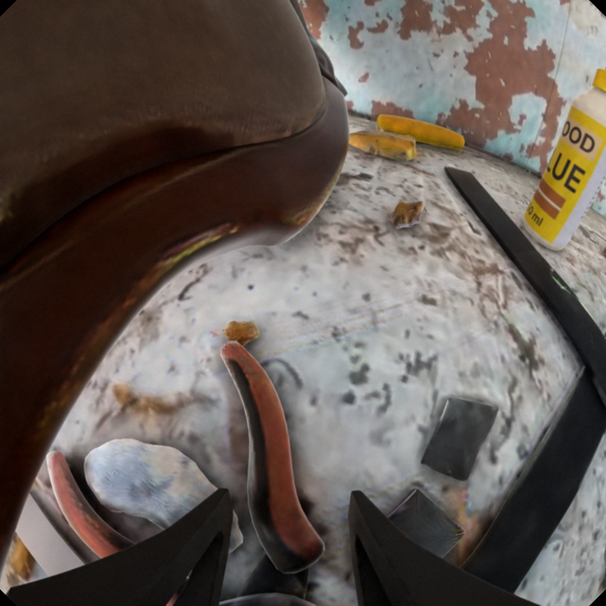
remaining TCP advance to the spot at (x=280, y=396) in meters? Around 0.049 m to go.
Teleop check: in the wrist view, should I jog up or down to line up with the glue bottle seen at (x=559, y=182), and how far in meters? It's 0.154 m up.
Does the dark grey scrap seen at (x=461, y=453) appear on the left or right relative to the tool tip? Pretty sure it's right.
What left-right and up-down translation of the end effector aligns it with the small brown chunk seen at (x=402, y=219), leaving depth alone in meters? Move 0.076 m to the right and 0.110 m up to align with the small brown chunk seen at (x=402, y=219).
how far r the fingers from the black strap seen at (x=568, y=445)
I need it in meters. 0.146 m in a straight line.
